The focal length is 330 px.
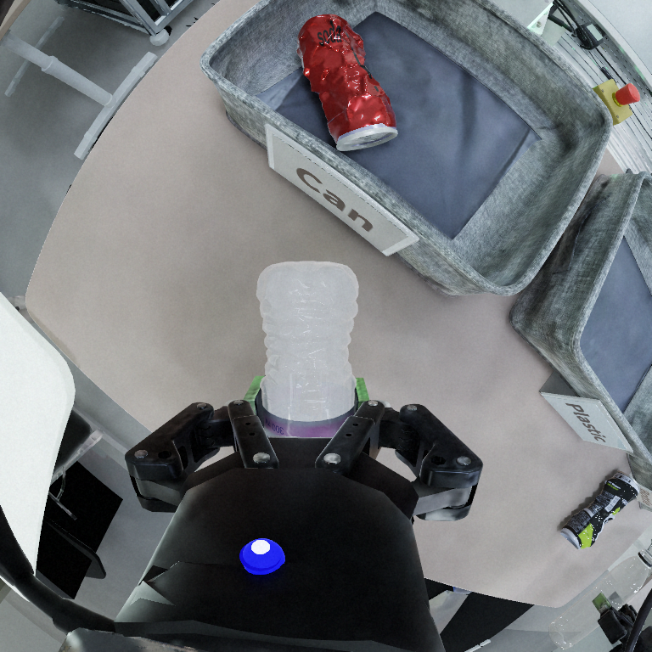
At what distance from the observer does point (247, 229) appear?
266 mm

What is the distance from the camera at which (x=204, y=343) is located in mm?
287

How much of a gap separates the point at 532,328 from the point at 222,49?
1.104 ft

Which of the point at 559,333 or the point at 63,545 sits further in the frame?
the point at 63,545

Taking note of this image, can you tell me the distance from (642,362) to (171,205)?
0.588 metres

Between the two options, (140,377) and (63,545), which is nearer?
(140,377)

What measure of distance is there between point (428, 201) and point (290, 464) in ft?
0.779

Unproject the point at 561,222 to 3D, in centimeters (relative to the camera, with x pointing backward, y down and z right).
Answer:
(-18.6, -7.6, 17.1)

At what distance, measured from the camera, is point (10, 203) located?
1.035 metres

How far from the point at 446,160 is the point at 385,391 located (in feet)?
0.715

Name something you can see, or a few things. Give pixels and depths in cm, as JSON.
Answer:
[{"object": "clear plastic bottle", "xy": [314, 291], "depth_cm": 15.0}, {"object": "can sign", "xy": [357, 203], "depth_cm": 20.9}, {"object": "plastic sign", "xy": [572, 412], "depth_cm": 27.0}, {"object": "crumpled red can", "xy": [351, 119], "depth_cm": 20.2}]

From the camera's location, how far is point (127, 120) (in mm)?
240

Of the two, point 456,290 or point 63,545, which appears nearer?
point 456,290

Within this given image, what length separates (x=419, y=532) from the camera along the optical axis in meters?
0.337

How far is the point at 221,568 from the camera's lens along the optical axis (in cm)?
4.4

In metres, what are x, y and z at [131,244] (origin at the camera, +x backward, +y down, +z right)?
(-0.267, -0.078, -0.186)

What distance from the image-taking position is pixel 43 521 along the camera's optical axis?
899 mm

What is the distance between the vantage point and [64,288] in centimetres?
27.5
